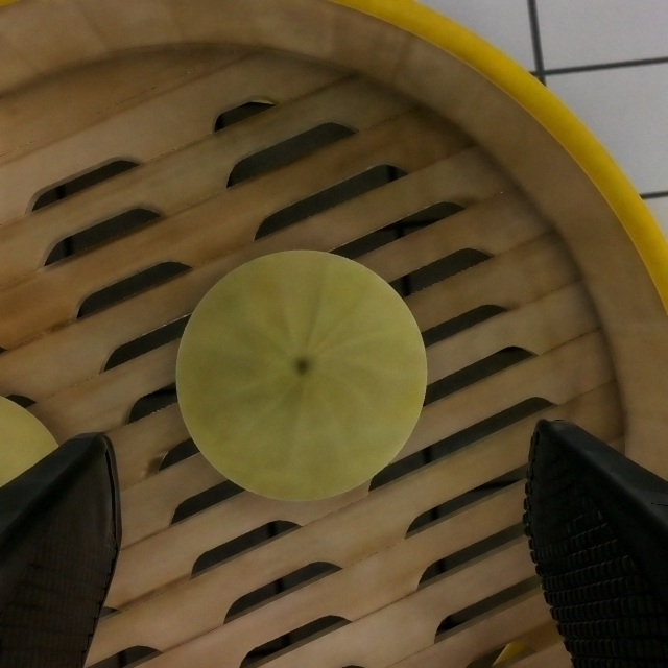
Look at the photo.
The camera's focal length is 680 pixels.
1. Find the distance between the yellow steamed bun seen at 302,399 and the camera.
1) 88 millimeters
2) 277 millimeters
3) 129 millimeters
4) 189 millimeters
3
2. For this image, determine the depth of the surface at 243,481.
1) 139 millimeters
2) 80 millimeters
1
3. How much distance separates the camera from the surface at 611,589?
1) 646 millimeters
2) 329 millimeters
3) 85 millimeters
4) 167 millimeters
3
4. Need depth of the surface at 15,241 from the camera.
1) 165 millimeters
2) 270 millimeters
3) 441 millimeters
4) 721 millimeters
1
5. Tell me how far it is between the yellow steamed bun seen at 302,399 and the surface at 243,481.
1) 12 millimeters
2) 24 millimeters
2
